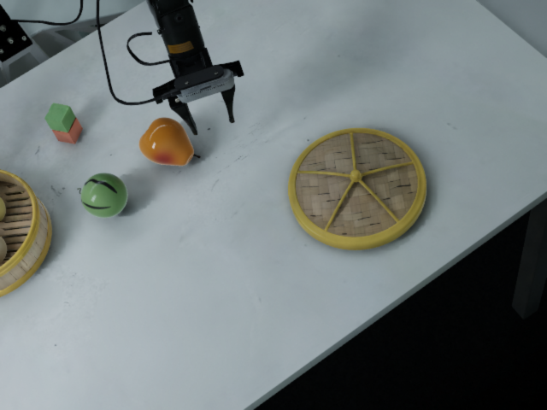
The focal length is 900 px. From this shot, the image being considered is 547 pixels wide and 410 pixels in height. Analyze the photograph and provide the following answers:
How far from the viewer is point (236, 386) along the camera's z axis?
4.338 feet

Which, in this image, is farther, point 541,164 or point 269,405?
point 269,405

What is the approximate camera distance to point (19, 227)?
1521mm

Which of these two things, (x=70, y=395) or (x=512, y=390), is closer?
(x=70, y=395)

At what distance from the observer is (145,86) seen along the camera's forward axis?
163.4 centimetres

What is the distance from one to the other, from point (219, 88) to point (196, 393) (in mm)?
452

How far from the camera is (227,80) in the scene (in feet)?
4.30

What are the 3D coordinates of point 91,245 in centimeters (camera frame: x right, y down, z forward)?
(-30.2, 6.7, 148.1)

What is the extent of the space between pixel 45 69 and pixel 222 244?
20.96 inches

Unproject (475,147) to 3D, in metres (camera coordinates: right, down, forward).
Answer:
(0.331, -0.094, 1.466)

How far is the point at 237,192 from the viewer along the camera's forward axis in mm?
1491

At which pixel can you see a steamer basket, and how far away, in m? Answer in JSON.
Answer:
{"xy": [40, 244], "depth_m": 1.465}

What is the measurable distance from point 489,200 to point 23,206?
30.75 inches

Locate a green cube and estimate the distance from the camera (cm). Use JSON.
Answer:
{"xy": [59, 116], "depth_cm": 154.0}

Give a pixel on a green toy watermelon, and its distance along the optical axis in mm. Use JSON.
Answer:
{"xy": [100, 189], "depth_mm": 1443}

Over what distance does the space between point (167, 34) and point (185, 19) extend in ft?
0.12

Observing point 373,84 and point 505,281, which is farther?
point 505,281

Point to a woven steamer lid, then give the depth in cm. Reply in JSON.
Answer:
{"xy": [383, 173], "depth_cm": 143.5}

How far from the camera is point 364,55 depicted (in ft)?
5.23

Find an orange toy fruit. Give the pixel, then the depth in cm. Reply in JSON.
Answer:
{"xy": [162, 133], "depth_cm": 148.0}

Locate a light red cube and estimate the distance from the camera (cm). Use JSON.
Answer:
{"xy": [71, 133], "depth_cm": 157.0}

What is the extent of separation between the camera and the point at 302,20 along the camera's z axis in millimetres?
1657

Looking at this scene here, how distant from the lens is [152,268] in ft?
4.73
